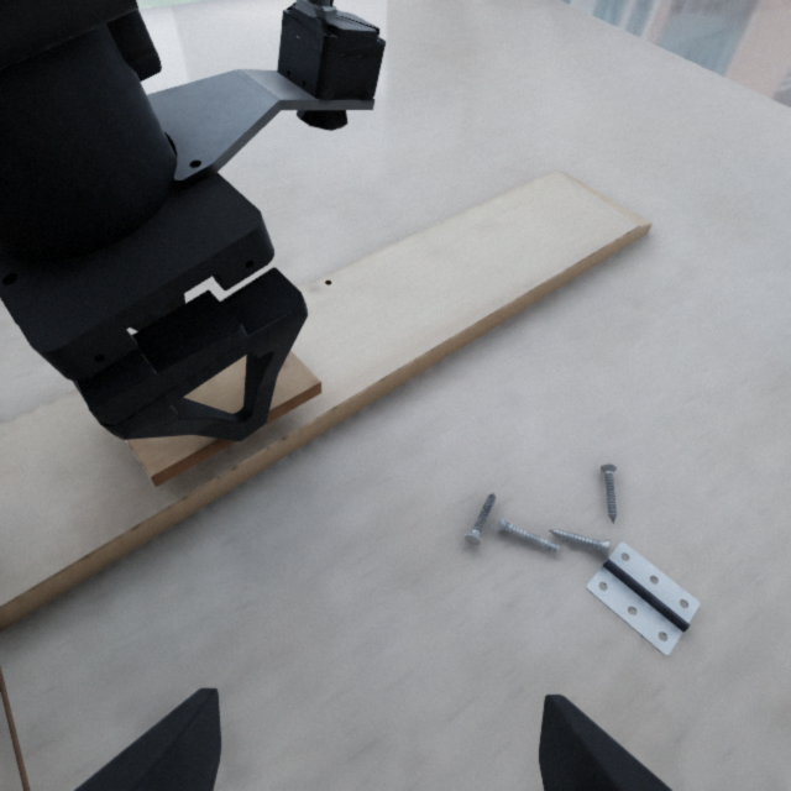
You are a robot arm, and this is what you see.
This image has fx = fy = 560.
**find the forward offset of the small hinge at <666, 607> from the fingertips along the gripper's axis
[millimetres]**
119 millimetres

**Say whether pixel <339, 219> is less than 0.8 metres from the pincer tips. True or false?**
true

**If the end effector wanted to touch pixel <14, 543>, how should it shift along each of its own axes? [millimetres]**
left by 143 millimetres, down by 30 millimetres and forward by 115 millimetres

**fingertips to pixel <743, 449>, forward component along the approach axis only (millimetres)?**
191 millimetres

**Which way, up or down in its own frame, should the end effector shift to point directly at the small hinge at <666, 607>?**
down

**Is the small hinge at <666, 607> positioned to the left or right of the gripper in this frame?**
right

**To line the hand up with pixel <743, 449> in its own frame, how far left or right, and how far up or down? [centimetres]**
right by 18.3 centimetres and down by 2.1 centimetres

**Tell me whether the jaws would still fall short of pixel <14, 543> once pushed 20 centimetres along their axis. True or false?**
false

